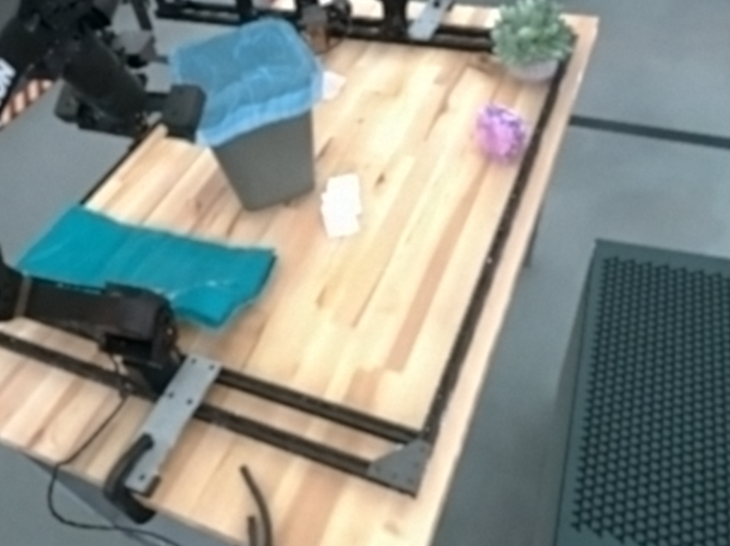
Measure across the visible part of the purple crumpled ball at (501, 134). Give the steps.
Actual span ≈ 9.2 cm
Endpoints: (479, 109), (516, 150)
Span in the image = √((516 − 479)² + (150 − 109)²) = 55 px
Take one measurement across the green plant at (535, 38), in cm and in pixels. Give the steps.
Actual span ≈ 14.6 cm
Endpoints: (495, 52), (574, 25)
Span in the image = √((574 − 495)² + (52 − 25)²) = 83 px
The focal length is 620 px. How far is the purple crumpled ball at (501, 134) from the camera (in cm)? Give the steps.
Distance = focal length × actual span ÷ span in the image = 620 × 9.2 ÷ 55 = 103.7 cm
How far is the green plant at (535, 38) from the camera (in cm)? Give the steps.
Distance = focal length × actual span ÷ span in the image = 620 × 14.6 ÷ 83 = 109.1 cm
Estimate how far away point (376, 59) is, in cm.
132.5
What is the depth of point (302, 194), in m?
1.061
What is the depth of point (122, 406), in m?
0.816
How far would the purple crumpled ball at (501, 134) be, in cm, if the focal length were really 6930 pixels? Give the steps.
Distance = focal length × actual span ÷ span in the image = 6930 × 9.2 ÷ 55 = 1159.2 cm
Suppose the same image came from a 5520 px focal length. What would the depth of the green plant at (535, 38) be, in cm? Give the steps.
Distance = focal length × actual span ÷ span in the image = 5520 × 14.6 ÷ 83 = 971.0 cm
